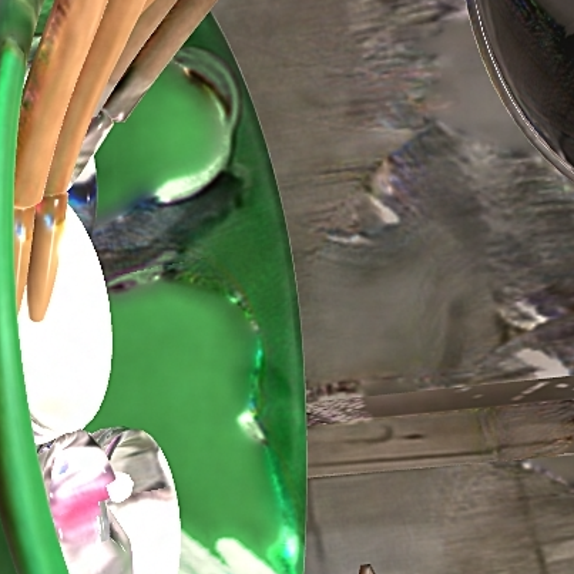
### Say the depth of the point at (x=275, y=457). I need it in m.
The point at (x=275, y=457) has a depth from the camera of 0.721 m.

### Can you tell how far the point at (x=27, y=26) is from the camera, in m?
The distance from the camera to the point at (x=27, y=26) comes out to 0.456 m.

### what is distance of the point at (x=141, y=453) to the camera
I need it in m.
The depth of the point at (x=141, y=453) is 0.647 m.

